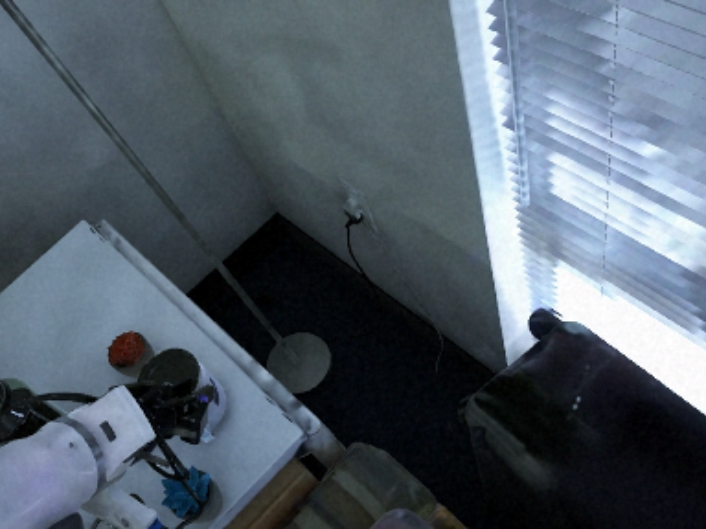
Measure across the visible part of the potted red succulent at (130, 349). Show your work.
Real span ≈ 6.0 cm
Edges: (117, 370), (141, 335)
Apparent span = √((141 − 117)² + (370 − 335)²) = 42 px
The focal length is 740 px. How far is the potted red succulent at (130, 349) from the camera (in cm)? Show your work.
Distance from the camera = focal length × real span ÷ apparent span = 740 × 6.0 ÷ 42 = 105.7 cm
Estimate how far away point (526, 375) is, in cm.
109.5
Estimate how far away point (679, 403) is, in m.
1.012
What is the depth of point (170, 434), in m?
0.831
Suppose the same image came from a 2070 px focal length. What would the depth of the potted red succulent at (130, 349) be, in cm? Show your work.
Distance from the camera = focal length × real span ÷ apparent span = 2070 × 6.0 ÷ 42 = 295.7 cm
